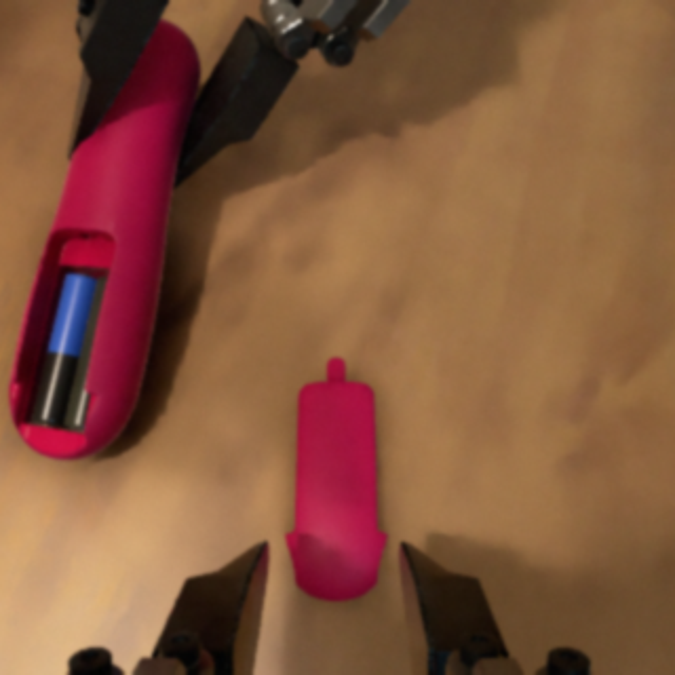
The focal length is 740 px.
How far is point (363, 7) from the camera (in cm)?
20.0
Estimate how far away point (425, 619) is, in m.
0.130
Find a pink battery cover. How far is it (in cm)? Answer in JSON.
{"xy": [338, 515], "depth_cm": 20.3}
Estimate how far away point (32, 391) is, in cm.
21.1
